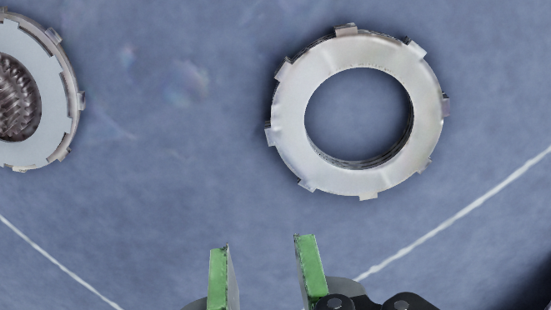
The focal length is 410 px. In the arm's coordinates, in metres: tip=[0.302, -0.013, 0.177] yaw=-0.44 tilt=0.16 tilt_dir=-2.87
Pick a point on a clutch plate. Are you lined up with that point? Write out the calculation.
Clutch plate: at (302, 153)
Where the gripper would land: (271, 147)
Error right in the image ≈ 0.017 m
Error up in the image ≈ 0.000 m
Image right, in the arm's axes = (cos(yaw), sin(yaw)) = (cos(-0.44), sin(-0.44)) = (0.905, -0.426)
Image up, in the arm's axes = (-sin(yaw), cos(yaw)) = (0.426, 0.905)
Move = error right * image right + error up * image up = 0.017 * (0.905, -0.426) + 0.000 * (0.426, 0.905) = (0.015, -0.007) m
New position = tip + move = (0.302, -0.013) + (0.015, -0.007) = (0.317, -0.020) m
Length of the move = sqrt(0.015^2 + (-0.007)^2) = 0.017 m
Lined up (within 0.02 m)? 0.017 < 0.02, so yes
